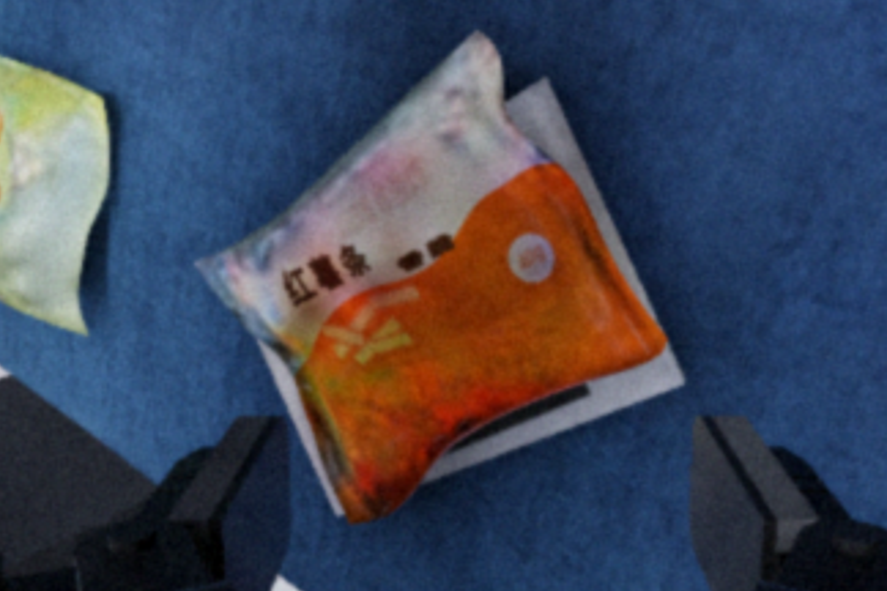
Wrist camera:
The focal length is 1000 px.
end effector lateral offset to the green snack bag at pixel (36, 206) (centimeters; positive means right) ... -16
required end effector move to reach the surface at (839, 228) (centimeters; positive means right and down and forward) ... [8, -2, 10]
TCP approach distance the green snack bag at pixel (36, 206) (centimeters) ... 21
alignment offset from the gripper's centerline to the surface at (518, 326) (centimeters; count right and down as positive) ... [1, 1]
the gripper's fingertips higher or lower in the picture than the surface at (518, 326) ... lower
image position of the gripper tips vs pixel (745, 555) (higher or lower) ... higher
